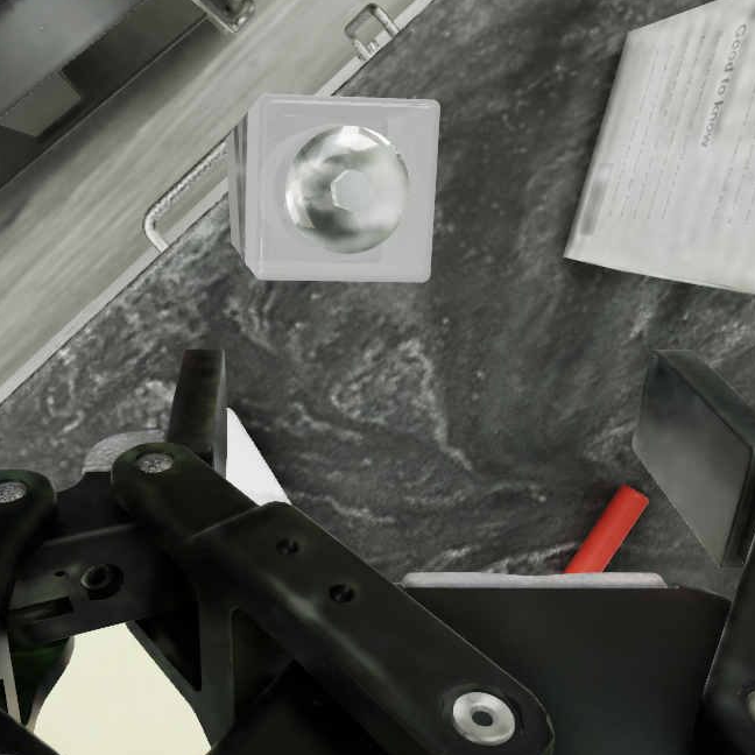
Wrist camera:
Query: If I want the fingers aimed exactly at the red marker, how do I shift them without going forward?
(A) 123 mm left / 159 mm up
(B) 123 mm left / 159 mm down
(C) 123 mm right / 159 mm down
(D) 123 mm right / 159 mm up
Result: (C)
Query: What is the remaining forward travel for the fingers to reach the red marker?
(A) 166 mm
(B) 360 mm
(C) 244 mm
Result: (A)
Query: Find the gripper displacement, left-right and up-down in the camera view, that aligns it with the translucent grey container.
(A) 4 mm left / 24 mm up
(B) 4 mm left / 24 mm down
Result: (A)
